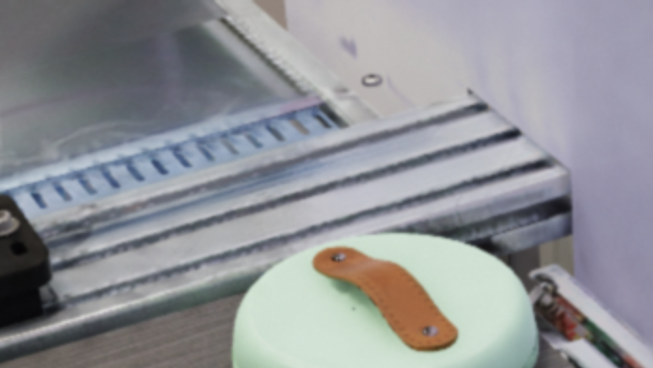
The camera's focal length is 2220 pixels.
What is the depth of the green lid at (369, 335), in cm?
79.3
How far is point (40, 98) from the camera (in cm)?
104.3
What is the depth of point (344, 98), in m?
1.012
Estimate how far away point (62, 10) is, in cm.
112.7
